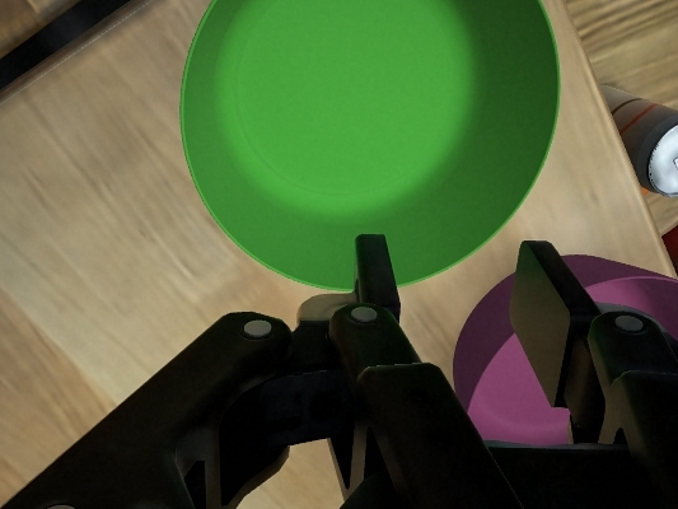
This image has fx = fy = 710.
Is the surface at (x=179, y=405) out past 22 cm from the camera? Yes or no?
No.
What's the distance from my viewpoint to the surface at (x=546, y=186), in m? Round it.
Approx. 0.30 m.
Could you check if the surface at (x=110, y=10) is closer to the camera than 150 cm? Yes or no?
Yes.
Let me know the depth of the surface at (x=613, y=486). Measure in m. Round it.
Approx. 0.09 m.
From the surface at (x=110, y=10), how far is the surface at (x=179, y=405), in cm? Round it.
Approx. 119 cm.
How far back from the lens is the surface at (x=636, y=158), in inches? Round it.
Approx. 21 in.
